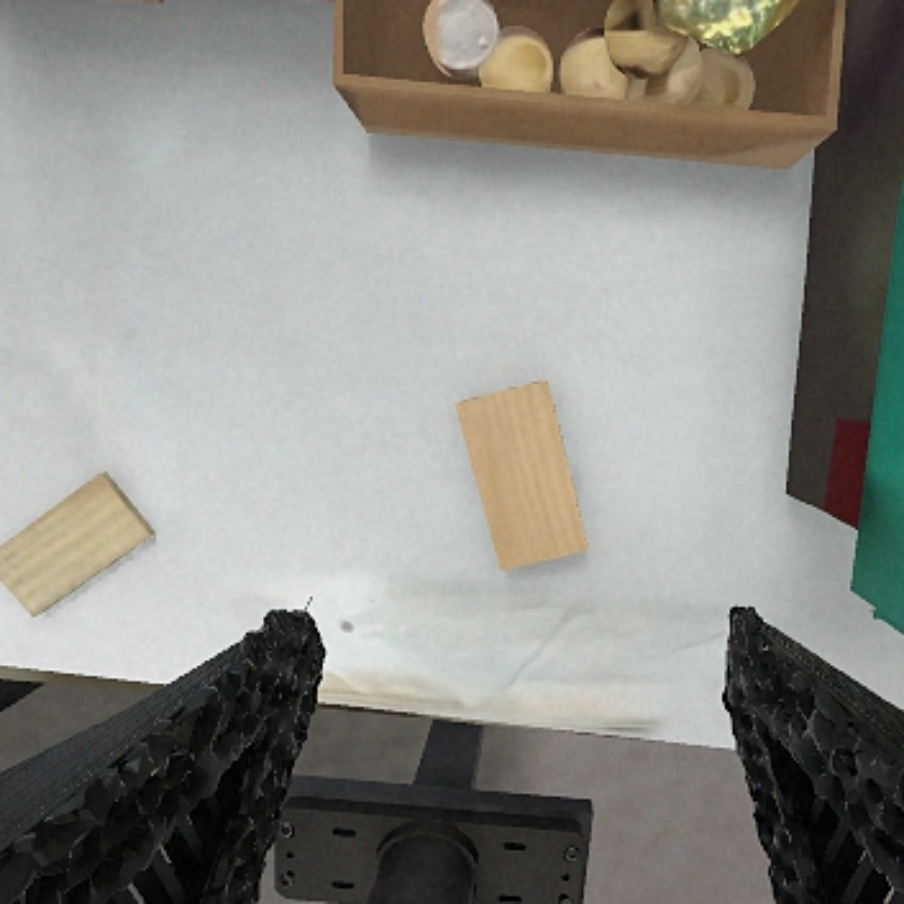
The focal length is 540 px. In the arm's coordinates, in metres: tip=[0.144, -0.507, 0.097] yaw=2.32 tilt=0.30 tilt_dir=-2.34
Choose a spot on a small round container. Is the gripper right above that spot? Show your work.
Small round container: pixel (472, 42)
Where the gripper would land: (534, 462)
Error right in the image: about -0.032 m
Error up in the image: about 0.212 m
Image right, in the arm's axes = (cos(yaw), sin(yaw)) = (cos(2.32), sin(2.32)) = (-0.681, 0.732)
Image up, in the arm's axes = (-sin(yaw), cos(yaw)) = (-0.732, -0.681)
Move = error right * image right + error up * image up = -0.032 * (-0.681, 0.732) + 0.212 * (-0.732, -0.681) = (-0.133, -0.168) m
Target = tip + move = (0.144, -0.507) + (-0.133, -0.168) = (0.011, -0.675) m
Distance to move = sqrt((-0.133)^2 + (-0.168)^2) = 0.214 m
Lined up (within 0.02 m)? 0.214 >= 0.02, so no
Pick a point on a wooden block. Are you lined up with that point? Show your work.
Wooden block: pixel (549, 516)
Where the gripper would land: (534, 462)
Error right in the image: about 0.009 m
Error up in the image: about -0.030 m
Image right, in the arm's axes = (cos(yaw), sin(yaw)) = (cos(2.32), sin(2.32)) = (-0.681, 0.732)
Image up, in the arm's axes = (-sin(yaw), cos(yaw)) = (-0.732, -0.681)
Move = error right * image right + error up * image up = 0.009 * (-0.681, 0.732) + (-0.030) * (-0.732, -0.681) = (0.016, 0.027) m
Target = tip + move = (0.144, -0.507) + (0.016, 0.027) = (0.160, -0.480) m
Distance to move = sqrt(0.016^2 + 0.027^2) = 0.031 m
Lined up (within 0.02 m)? 0.031 >= 0.02, so no
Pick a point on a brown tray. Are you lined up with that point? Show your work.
Brown tray: pixel (390, 34)
Where the gripper would land: (534, 462)
Error right in the image: about -0.077 m
Error up in the image: about 0.222 m
Image right, in the arm's axes = (cos(yaw), sin(yaw)) = (cos(2.32), sin(2.32)) = (-0.681, 0.732)
Image up, in the arm's axes = (-sin(yaw), cos(yaw)) = (-0.732, -0.681)
Move = error right * image right + error up * image up = -0.077 * (-0.681, 0.732) + 0.222 * (-0.732, -0.681) = (-0.110, -0.208) m
Target = tip + move = (0.144, -0.507) + (-0.110, -0.208) = (0.034, -0.715) m
Distance to move = sqrt((-0.110)^2 + (-0.208)^2) = 0.235 m
Lined up (within 0.02 m)? 0.235 >= 0.02, so no
